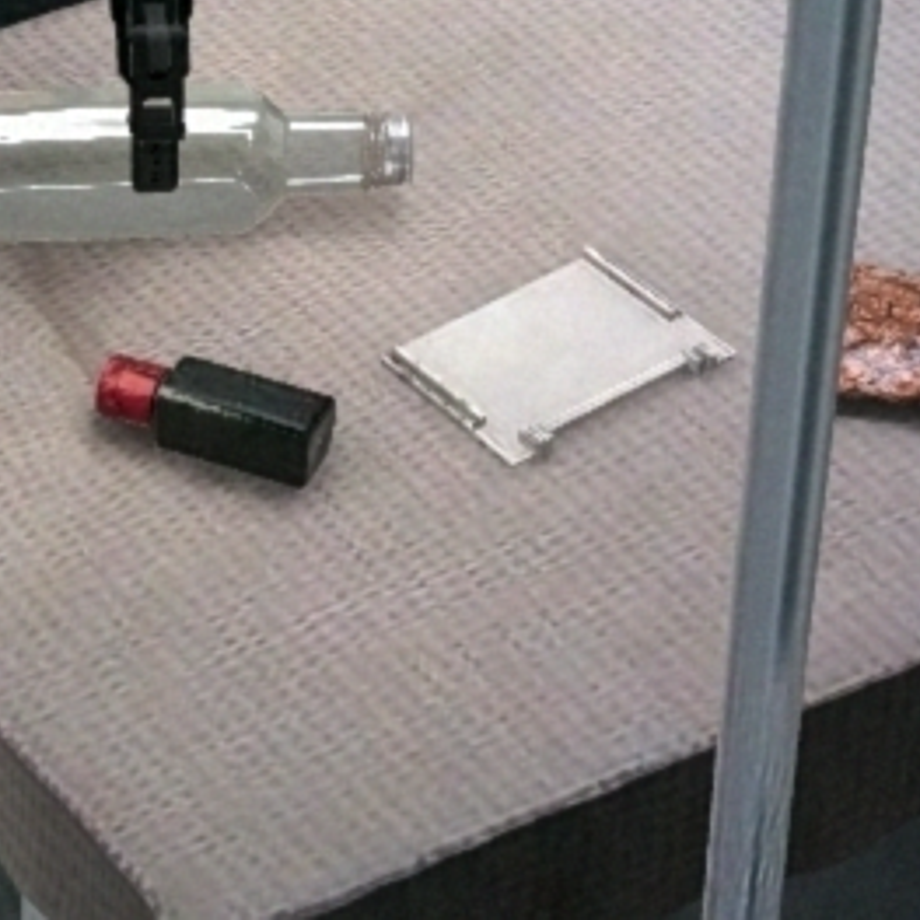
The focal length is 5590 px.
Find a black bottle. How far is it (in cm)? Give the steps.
Pixel: (295, 418)
Opposite edges: (154, 395), (328, 446)
Span in pixels = √((328 - 154)² + (446 - 395)²) = 181 px
Real span ≈ 8.3 cm
Distance = focal length × real span / span in pixels = 5590 × 8.3 / 181 = 256.3 cm
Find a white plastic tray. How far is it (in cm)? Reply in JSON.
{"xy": [554, 372], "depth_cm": 260.9}
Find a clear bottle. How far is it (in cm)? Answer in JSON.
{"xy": [36, 183], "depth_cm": 266.7}
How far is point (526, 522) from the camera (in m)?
2.526
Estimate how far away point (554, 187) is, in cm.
272.8
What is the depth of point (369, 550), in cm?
251.1
